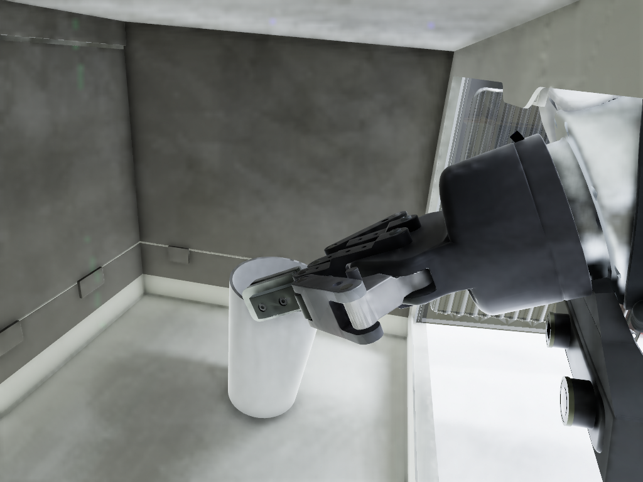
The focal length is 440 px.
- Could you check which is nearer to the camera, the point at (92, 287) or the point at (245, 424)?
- The point at (245, 424)
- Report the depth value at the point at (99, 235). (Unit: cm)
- Around 38.1 cm
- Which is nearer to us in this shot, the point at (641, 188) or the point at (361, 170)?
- The point at (641, 188)
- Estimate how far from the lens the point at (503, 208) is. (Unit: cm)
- Around 17.3 cm
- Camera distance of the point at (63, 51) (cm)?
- Around 31.4 cm
